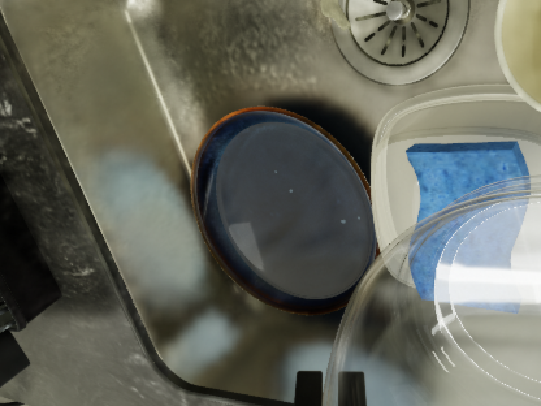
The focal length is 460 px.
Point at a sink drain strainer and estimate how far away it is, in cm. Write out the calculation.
Pixel: (402, 34)
Edges: (348, 7), (447, 7)
Size in the image = 447 - 348 = 99 px
True size ≈ 8.1 cm
Distance = focal length · true size / size in the image = 460 · 8.1 / 99 = 37.6 cm
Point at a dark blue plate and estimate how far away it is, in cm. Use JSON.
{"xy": [271, 201], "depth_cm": 45.7}
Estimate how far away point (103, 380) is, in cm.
50.3
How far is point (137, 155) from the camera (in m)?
0.450
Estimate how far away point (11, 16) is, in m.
0.369
